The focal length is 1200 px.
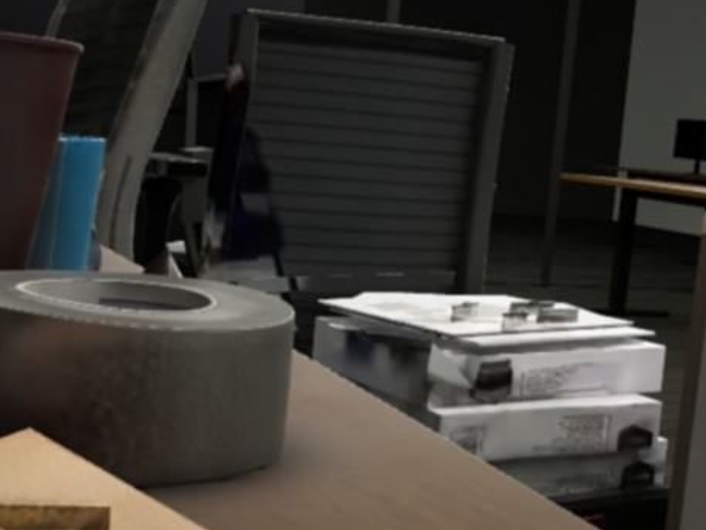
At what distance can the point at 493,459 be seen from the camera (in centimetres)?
114.7

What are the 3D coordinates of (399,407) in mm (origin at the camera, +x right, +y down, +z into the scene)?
(45, 137, 1166)

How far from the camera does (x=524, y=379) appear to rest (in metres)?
1.188

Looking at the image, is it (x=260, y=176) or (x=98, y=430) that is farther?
(x=260, y=176)

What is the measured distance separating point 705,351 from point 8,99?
0.423 metres

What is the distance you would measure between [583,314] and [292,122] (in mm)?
561

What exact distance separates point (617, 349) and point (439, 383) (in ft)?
0.773

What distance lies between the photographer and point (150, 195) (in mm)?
1829

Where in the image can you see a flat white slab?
(468, 315)

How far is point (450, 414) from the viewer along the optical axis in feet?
3.652

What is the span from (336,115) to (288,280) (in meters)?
0.250

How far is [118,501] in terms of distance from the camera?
0.840 ft

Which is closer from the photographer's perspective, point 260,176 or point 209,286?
point 209,286

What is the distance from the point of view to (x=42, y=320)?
0.328 meters

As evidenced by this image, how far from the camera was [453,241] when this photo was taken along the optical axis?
1.868 m

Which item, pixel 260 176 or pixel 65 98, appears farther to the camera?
pixel 260 176

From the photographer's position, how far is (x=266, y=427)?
1.202ft

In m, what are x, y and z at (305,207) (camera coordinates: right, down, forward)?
(-0.070, -0.084, 1.756)
